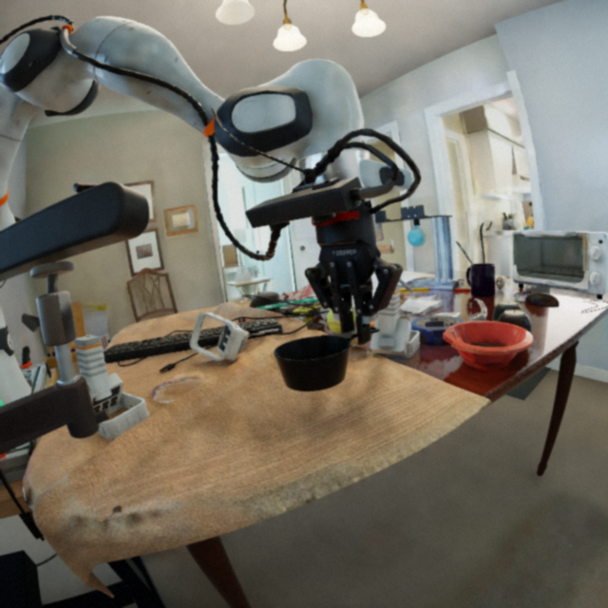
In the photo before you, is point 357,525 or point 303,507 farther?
point 303,507

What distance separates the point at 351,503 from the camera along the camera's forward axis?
106.7cm

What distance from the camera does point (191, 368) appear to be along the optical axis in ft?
1.820

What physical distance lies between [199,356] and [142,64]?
52.6cm

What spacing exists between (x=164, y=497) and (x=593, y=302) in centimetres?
104.9

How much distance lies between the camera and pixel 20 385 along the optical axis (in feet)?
1.359

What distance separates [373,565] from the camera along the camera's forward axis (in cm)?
75.5

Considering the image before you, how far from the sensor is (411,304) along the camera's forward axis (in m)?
0.820

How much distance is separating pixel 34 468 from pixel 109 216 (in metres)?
0.339

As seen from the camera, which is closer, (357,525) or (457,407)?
(457,407)

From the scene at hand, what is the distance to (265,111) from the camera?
292mm

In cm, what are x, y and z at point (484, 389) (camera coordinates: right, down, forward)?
(24.3, 11.4, 36.5)

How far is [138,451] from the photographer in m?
0.292

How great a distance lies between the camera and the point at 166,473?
0.261m

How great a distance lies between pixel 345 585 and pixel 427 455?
750 mm

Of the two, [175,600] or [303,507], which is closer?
[175,600]

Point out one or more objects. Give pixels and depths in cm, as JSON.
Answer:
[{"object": "black keyboard", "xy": [176, 343], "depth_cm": 66.1}, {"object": "small black pan", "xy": [328, 364], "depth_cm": 31.0}, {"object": "red bowl", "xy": [483, 335], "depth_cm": 48.6}, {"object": "toaster oven", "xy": [541, 264], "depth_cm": 82.2}]

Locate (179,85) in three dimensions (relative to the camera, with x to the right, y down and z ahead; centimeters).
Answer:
(-18.0, -31.4, 35.5)
